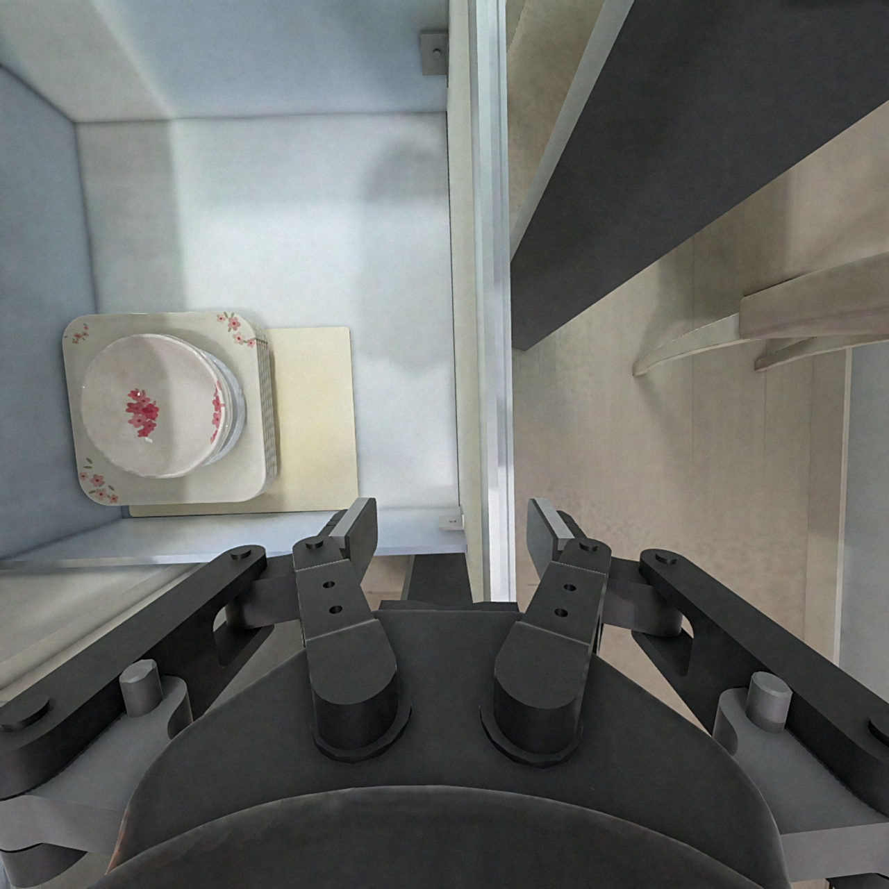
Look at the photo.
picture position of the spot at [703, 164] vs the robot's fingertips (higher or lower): higher
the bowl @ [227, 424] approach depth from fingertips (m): 0.268
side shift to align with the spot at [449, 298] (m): 0.009 to the left
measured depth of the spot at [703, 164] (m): 0.257
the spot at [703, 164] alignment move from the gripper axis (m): 0.172 to the right, 0.197 up
